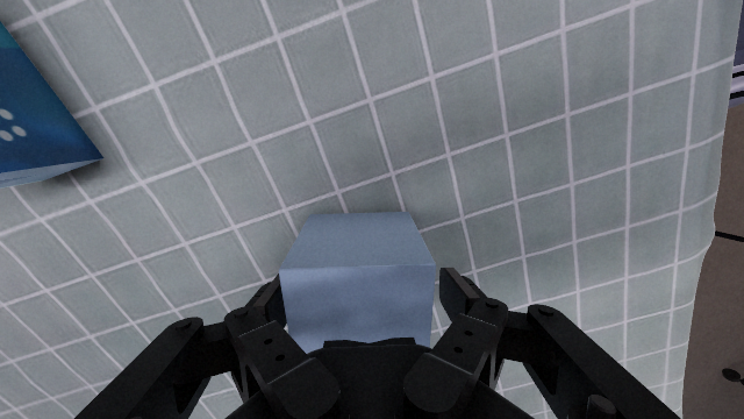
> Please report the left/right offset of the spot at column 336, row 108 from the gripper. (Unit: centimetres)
1.8 left
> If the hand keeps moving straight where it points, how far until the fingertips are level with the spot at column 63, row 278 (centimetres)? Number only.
3.9
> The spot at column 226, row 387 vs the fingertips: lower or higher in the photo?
lower
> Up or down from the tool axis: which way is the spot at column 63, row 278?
down
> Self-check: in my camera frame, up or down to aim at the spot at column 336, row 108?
up
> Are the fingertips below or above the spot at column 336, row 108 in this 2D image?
below
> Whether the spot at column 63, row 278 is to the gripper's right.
no
